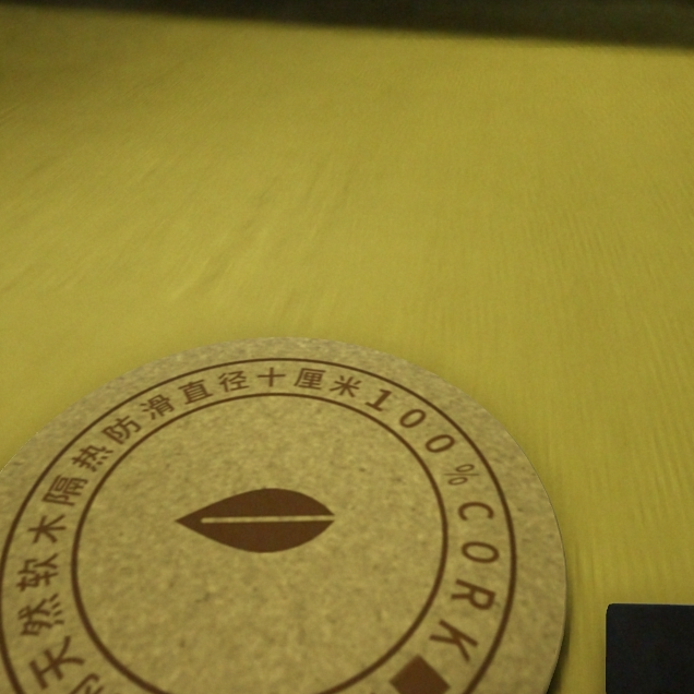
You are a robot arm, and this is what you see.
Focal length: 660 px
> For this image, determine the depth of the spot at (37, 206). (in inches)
approx. 8.2 inches
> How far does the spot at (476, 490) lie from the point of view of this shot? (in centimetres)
approx. 11.6 centimetres
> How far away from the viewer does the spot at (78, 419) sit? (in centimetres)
approx. 12.8 centimetres
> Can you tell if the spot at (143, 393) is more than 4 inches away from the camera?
yes
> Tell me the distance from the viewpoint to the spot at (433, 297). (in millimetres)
approx. 172 millimetres
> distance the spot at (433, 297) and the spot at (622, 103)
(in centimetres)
approx. 17.5 centimetres
